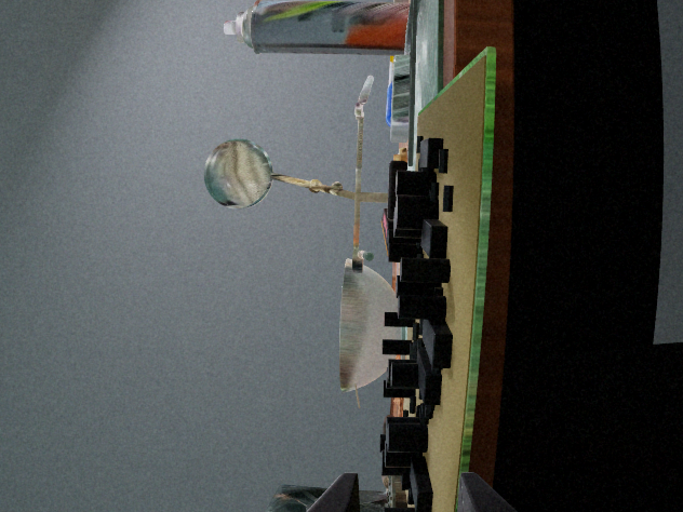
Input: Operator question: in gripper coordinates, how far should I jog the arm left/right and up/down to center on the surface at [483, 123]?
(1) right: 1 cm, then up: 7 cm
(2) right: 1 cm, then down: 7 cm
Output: (1)
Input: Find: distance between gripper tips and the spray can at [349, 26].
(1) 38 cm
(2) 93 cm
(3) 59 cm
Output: (1)
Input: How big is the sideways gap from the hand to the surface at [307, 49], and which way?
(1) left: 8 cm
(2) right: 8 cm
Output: (1)
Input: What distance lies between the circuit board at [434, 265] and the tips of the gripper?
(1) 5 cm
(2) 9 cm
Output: (1)
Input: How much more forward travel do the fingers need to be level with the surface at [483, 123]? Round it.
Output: 1 cm.
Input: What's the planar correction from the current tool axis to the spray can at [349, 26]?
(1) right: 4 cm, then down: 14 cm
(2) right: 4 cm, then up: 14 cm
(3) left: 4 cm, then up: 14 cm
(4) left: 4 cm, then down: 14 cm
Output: (3)
